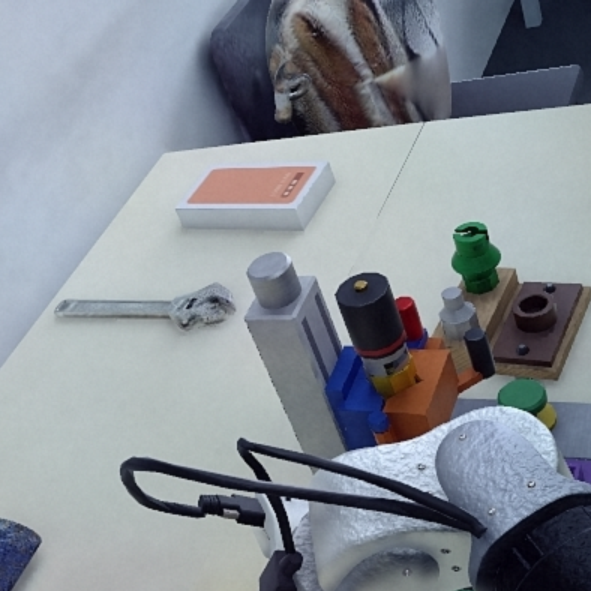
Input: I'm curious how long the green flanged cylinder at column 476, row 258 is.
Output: 0.066 metres.
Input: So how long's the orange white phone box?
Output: 0.188 metres.
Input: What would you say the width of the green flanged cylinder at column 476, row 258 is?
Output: 0.043 metres.
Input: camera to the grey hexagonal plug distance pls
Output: 0.850 metres.
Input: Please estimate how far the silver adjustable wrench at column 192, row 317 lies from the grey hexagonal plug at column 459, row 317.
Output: 0.319 metres.
